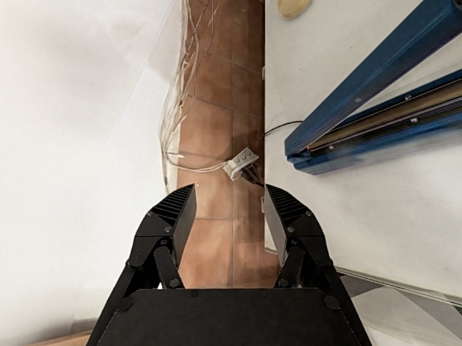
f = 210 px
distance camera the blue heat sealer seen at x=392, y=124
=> Approx. 11.3 in
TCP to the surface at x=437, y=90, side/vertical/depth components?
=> 9.2 in right, then 3.0 in up, then 3.9 in forward
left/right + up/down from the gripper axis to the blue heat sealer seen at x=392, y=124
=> 8.5 in right, then 1.2 in up
